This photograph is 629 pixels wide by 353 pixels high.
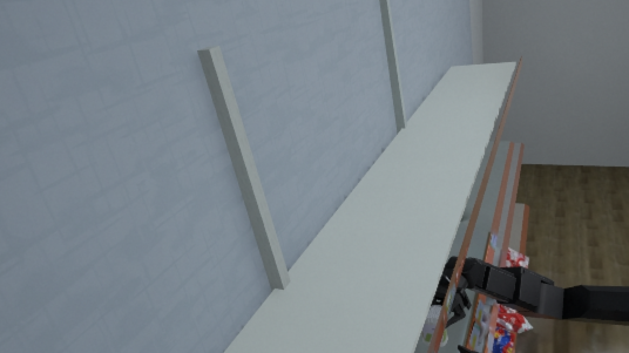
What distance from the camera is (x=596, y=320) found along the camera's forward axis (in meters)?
1.10

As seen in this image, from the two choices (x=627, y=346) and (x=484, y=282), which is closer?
(x=484, y=282)

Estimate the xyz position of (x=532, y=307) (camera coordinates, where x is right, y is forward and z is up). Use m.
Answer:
(0.602, 1.190, -0.357)

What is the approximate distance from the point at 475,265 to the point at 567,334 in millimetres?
1737

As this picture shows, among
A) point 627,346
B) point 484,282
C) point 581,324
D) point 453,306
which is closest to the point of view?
point 453,306

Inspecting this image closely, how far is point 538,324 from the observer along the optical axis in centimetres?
248.1

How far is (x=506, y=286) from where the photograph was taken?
3.840 ft

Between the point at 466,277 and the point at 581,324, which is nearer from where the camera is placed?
the point at 466,277

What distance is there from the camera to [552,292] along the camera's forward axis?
3.983ft

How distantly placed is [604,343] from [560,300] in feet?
4.84

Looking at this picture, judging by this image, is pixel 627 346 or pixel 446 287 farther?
pixel 627 346

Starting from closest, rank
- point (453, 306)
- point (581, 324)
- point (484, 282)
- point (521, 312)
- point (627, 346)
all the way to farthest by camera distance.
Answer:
point (453, 306), point (484, 282), point (521, 312), point (627, 346), point (581, 324)

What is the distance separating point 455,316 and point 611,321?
398 mm

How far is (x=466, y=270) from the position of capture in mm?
1090

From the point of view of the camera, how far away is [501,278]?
3.827 ft

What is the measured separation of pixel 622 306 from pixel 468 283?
35.6cm

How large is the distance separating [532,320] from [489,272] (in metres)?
1.68

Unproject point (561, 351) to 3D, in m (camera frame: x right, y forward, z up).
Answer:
(1.318, 2.292, -0.918)

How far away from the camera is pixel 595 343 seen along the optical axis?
7.525 feet

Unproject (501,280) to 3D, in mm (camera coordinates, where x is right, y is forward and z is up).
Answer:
(506, 1166, -277)

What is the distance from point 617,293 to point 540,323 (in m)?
1.64

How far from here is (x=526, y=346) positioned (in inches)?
93.03

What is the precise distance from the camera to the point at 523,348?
7.718ft
